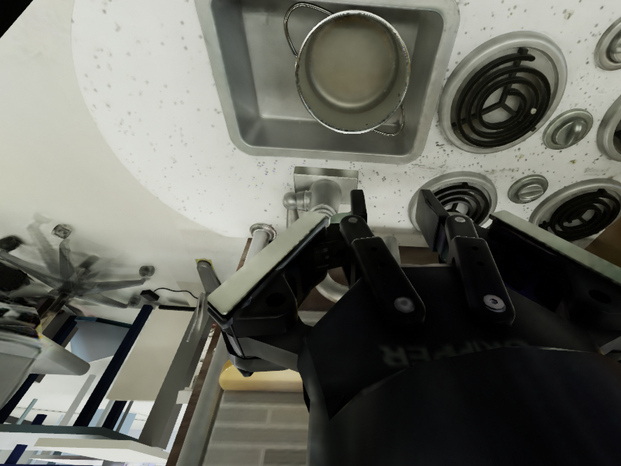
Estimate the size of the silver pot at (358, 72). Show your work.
True size ≈ 12.8 cm
Edge pixels: (295, 63), (410, 77)
Size in pixels = √((410 − 295)² + (77 − 63)²) = 116 px
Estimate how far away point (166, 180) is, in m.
0.408
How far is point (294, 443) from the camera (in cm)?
28.0
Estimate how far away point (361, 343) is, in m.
0.073
